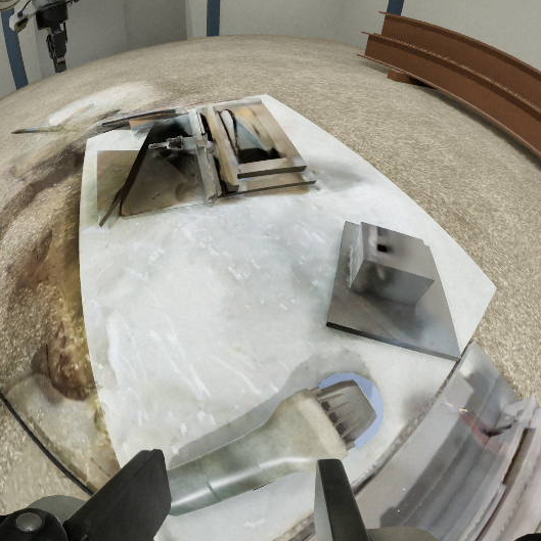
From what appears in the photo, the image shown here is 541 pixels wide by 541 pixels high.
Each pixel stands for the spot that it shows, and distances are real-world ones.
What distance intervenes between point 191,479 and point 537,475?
366mm

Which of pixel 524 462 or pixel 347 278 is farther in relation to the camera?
pixel 347 278

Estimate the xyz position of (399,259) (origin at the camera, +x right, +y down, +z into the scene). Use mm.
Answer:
(176, -17, 362)

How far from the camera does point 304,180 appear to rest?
1.859ft

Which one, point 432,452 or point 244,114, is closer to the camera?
point 432,452

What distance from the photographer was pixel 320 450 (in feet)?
0.70

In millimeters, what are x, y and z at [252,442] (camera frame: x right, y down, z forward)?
(-19, 158, 228)

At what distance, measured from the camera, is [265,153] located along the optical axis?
1.868ft

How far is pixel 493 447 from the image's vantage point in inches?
9.28

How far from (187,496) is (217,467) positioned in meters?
0.04

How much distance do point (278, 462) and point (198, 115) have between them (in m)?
0.67

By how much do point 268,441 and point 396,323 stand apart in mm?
249

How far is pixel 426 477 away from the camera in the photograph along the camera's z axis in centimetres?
23.9

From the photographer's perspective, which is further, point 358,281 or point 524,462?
point 358,281

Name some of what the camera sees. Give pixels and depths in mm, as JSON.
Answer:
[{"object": "grey-green angle grinder", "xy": [349, 415], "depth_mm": 235}, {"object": "dark grey steel fixture", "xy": [389, 306], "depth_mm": 391}]

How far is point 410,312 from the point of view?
386 mm

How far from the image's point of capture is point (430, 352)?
35.2 centimetres

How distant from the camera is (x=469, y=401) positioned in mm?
299
